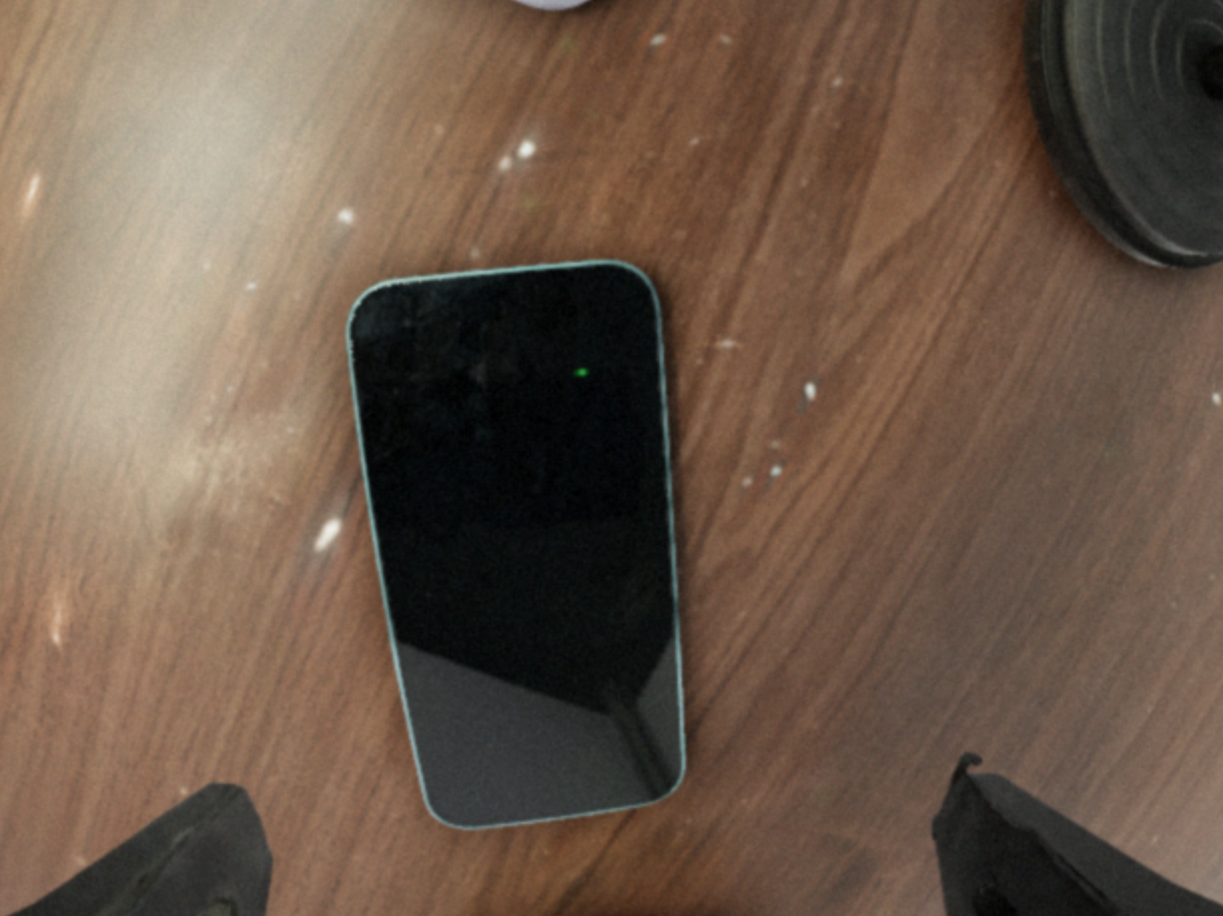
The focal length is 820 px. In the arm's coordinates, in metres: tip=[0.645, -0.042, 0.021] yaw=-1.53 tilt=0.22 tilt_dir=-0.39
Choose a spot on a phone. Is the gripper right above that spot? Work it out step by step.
Phone: pixel (548, 492)
Spot straight below the gripper: (556, 554)
Gap right in the picture ~ -0.002 m
Gap up in the picture ~ 0.016 m
Picture right, in the arm's axes = (cos(yaw), sin(yaw)) = (cos(-1.53), sin(-1.53)) = (0.041, -0.999)
Picture up, in the arm's axes = (-sin(yaw), cos(yaw)) = (0.999, 0.041)
Move = gap right * picture right + gap up * picture up = -0.002 * (0.041, -0.999) + 0.016 * (0.999, 0.041) = (0.016, 0.003) m
Target = tip + move = (0.645, -0.042) + (0.016, 0.003) = (0.661, -0.039) m
Distance to move = sqrt(0.016**2 + 0.003**2) = 0.016 m
Lined up (within 0.02 m)? 0.016 < 0.02, so yes
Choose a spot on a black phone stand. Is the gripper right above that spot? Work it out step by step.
Black phone stand: pixel (1163, 123)
Spot straight below the gripper: (556, 554)
Gap right in the picture ~ 0.162 m
Gap up in the picture ~ 0.111 m
Picture right, in the arm's axes = (cos(yaw), sin(yaw)) = (cos(-1.53), sin(-1.53)) = (0.041, -0.999)
Picture up, in the arm's axes = (-sin(yaw), cos(yaw)) = (0.999, 0.041)
Move = gap right * picture right + gap up * picture up = 0.162 * (0.041, -0.999) + 0.111 * (0.999, 0.041) = (0.118, -0.157) m
Target = tip + move = (0.645, -0.042) + (0.118, -0.157) = (0.763, -0.199) m
Distance to move = sqrt(0.118**2 + (-0.157)**2) = 0.196 m
Lined up (within 0.02 m)? 0.196 >= 0.02, so no
